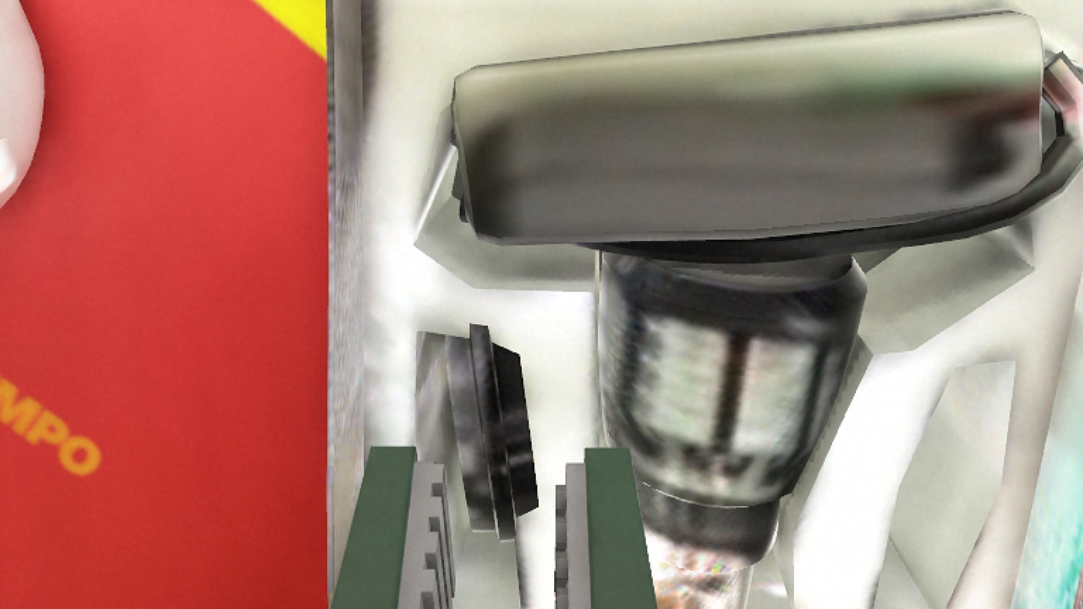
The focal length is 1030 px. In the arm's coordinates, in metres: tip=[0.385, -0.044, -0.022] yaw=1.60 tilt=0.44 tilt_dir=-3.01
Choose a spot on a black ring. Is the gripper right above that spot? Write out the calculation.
Black ring: at (477, 426)
Spot straight below the gripper: (518, 436)
Error right in the image ~ -0.006 m
Error up in the image ~ 0.001 m
Image right, in the arm's axes = (cos(yaw), sin(yaw)) = (cos(1.60), sin(1.60)) = (-0.029, 1.000)
Image up, in the arm's axes = (-sin(yaw), cos(yaw)) = (-1.000, -0.029)
Move = error right * image right + error up * image up = -0.006 * (-0.029, 1.000) + 0.001 * (-1.000, -0.029) = (-0.001, -0.006) m
Target = tip + move = (0.385, -0.044) + (-0.001, -0.006) = (0.384, -0.050) m
Distance to move = sqrt((-0.001)**2 + (-0.006)**2) = 0.006 m
Lined up (within 0.02 m)? 0.006 < 0.02, so yes
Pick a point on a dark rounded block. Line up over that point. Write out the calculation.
Dark rounded block: at (783, 168)
Spot straight below the gripper: (518, 436)
Error right in the image ~ 0.032 m
Error up in the image ~ 0.036 m
Image right, in the arm's axes = (cos(yaw), sin(yaw)) = (cos(1.60), sin(1.60)) = (-0.029, 1.000)
Image up, in the arm's axes = (-sin(yaw), cos(yaw)) = (-1.000, -0.029)
Move = error right * image right + error up * image up = 0.032 * (-0.029, 1.000) + 0.036 * (-1.000, -0.029) = (-0.037, 0.031) m
Target = tip + move = (0.385, -0.044) + (-0.037, 0.031) = (0.348, -0.013) m
Distance to move = sqrt((-0.037)**2 + 0.031**2) = 0.048 m
Lined up before moving (within 0.02 m)? 0.048 >= 0.02, so no
